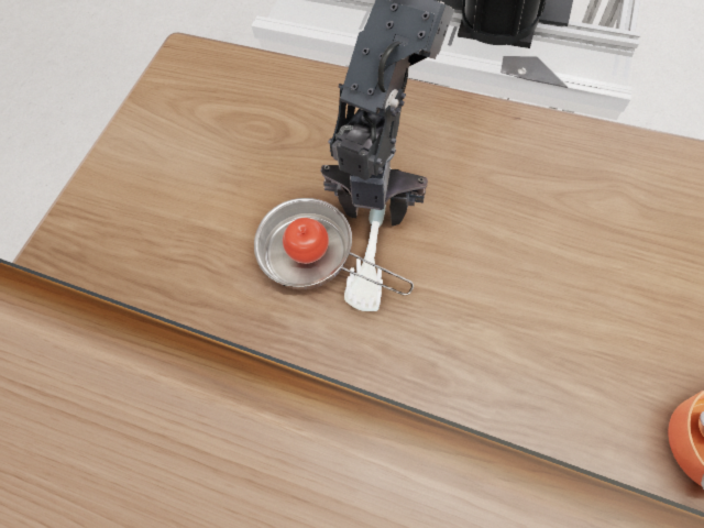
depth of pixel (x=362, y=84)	37.4 centimetres.
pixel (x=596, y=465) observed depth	42.9 centimetres.
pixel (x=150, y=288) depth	52.8 centimetres.
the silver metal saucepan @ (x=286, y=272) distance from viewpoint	52.4 centimetres.
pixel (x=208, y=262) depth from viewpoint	53.7 centimetres.
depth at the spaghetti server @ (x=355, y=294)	48.5 centimetres.
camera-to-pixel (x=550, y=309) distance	49.0 centimetres.
